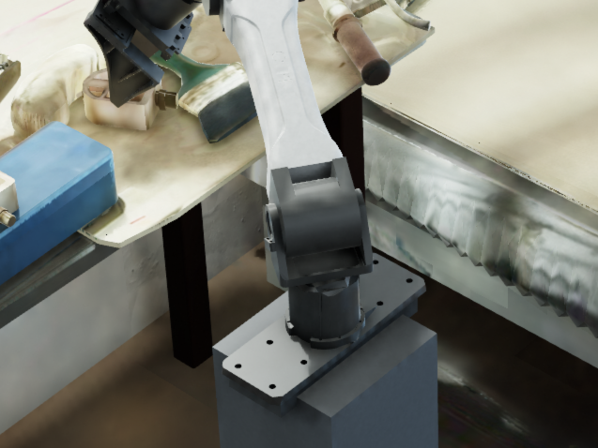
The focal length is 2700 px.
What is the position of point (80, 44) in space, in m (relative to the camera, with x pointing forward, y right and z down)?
(2.936, -0.239, -0.196)

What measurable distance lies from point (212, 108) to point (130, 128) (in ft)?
0.297

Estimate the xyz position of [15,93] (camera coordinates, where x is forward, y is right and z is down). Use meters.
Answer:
(2.923, -0.308, -0.142)

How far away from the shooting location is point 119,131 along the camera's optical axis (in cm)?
286.2

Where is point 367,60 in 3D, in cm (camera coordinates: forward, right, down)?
(289.6, 7.4, -17.6)

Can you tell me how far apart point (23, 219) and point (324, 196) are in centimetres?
47.6

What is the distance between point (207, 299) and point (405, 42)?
701 millimetres

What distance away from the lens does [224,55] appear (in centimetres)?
296.2

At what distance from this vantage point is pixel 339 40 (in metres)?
2.939

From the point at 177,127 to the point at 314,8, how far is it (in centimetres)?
25.9

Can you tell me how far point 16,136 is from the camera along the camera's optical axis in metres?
2.863

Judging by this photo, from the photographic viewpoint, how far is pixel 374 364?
7.693ft

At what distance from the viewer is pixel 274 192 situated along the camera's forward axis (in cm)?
229.5

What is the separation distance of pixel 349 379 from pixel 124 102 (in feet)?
1.974

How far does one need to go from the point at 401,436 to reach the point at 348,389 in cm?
10.4

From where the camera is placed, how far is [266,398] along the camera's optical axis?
2.296 meters

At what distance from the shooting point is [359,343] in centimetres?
235.1

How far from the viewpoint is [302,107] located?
7.655 ft
